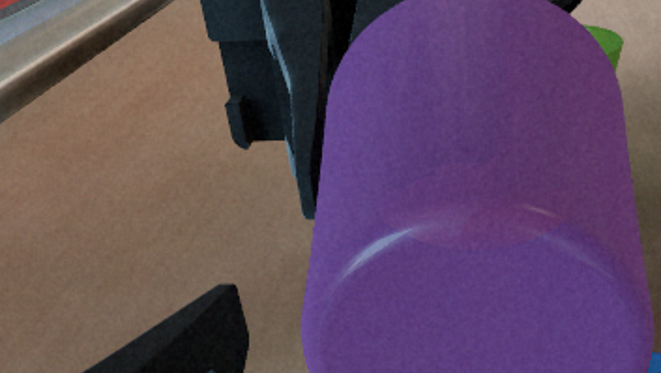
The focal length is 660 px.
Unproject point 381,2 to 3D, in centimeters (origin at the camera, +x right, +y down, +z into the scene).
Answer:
(1.5, -5.2, 18.6)

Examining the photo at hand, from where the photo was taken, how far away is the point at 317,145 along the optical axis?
0.161 meters

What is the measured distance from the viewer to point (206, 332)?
0.106 metres

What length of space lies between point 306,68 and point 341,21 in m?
0.043

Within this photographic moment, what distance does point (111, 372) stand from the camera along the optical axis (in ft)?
0.288

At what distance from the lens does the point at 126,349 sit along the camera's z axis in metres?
0.094

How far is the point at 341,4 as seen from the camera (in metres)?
0.206

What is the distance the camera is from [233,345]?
11.7cm

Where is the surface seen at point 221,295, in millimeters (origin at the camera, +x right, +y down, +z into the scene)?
(-17, 18, 113)

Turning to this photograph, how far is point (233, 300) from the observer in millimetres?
117

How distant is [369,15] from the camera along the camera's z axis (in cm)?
18.3
